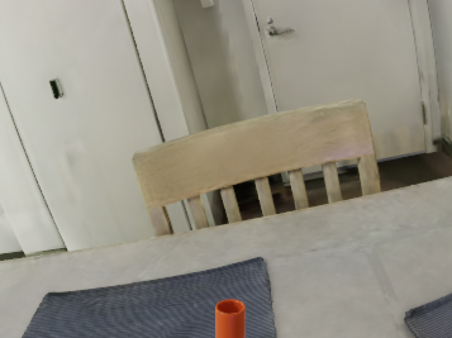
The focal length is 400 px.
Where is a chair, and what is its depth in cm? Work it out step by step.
Pixel: (320, 138)
Edge pixels: (140, 190), (373, 143)
Size in pixels = √((373 - 140)² + (190 - 143)²) = 238 px
Physical size ≈ 41.0 cm
Distance from the camera = focal length · physical size / size in pixels = 400 · 41.0 / 238 = 68.9 cm
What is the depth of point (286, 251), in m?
0.518
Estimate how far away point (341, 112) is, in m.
0.647
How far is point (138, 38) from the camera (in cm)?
167.9
